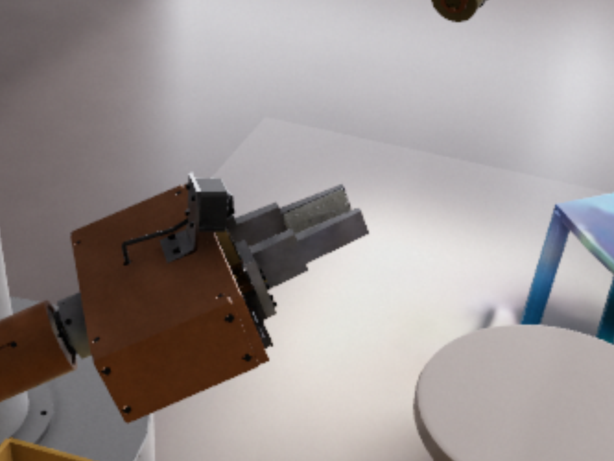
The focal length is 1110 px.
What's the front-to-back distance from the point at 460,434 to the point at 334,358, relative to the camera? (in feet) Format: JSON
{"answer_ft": 2.6}
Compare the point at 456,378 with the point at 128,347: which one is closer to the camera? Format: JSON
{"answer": "point at 128,347"}
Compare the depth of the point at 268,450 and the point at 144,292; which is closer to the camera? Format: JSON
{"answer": "point at 144,292"}
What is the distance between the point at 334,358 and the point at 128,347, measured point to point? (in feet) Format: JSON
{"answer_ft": 5.3}
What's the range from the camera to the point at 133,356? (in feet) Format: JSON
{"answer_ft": 1.8}
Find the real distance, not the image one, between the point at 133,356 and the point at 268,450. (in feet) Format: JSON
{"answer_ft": 4.6}
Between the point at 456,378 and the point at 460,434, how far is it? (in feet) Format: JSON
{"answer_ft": 0.3}
